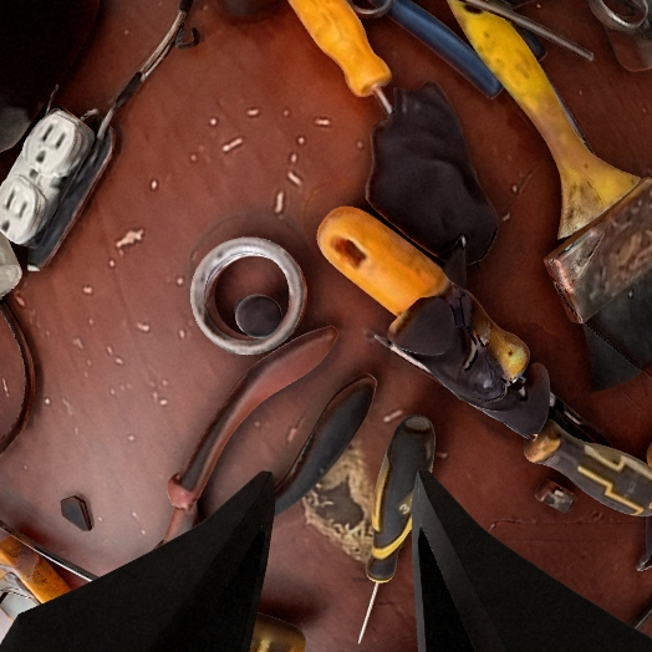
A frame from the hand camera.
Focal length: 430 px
The distance from the camera to the point at (324, 612) is 188 mm.
The red black pliers at (293, 358) lies at roughly 168 mm from the camera.
From the red black pliers at (293, 358) to the small black yellow screwdriver at (386, 505) it is 71 mm.
Measured in 3D, the distance from the point at (139, 373) to the point at (503, 250) is 171 mm.
In camera coordinates, the small black yellow screwdriver at (386, 505) has a depth of 165 mm.
The point at (503, 250) sits 178 mm from the camera.
